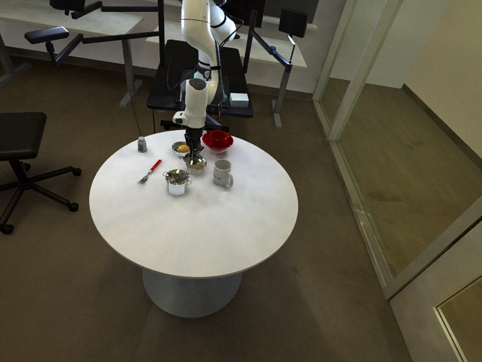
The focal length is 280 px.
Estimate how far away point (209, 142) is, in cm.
149.9
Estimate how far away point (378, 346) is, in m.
1.562
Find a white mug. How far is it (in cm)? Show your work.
Pixel: (222, 165)
Edge pixels: (222, 159), (222, 185)
Size in the image = 185 − 159 = 26 px
Physical size ≈ 12.2 cm
Distance from the camera = focal length × physical size ÷ size in the image = 280 × 12.2 ÷ 26 = 131.4 cm
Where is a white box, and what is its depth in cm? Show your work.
Pixel: (241, 102)
Edge pixels: (229, 99), (248, 100)
Size in the image = √((248 − 229)² + (100 − 99)²) = 19 px
Physical size ≈ 10.9 cm
Distance from the camera = focal length × physical size ÷ size in the image = 280 × 10.9 ÷ 19 = 160.6 cm
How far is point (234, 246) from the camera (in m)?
1.045
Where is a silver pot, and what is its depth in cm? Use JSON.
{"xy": [175, 189], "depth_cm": 116.5}
